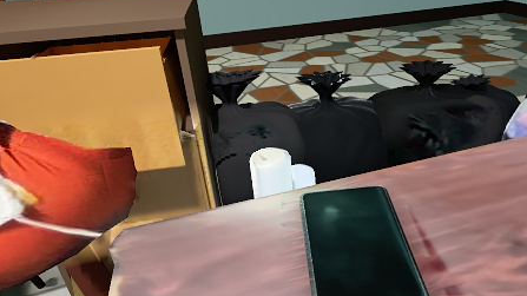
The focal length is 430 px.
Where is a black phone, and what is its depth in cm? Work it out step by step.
Position in the image: (349, 229)
Edges: (306, 261), (410, 247)
Span in the image = √((410 − 306)² + (261 − 247)²) = 105 px
Real span ≈ 7.7 cm
Distance = focal length × real span / span in the image = 430 × 7.7 / 105 = 31.5 cm
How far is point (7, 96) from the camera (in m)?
0.811
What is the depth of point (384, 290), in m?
0.285
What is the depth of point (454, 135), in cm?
146.6
